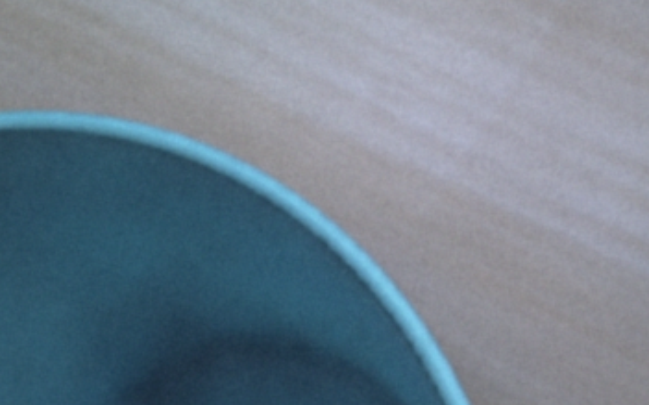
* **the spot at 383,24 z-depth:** 210 mm
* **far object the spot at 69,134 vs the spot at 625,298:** The spot at 625,298
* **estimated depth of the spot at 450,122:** 203 mm
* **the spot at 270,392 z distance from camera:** 195 mm
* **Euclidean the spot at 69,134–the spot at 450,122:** 108 mm
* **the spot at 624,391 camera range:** 188 mm
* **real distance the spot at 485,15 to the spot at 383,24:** 18 mm
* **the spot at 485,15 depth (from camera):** 206 mm
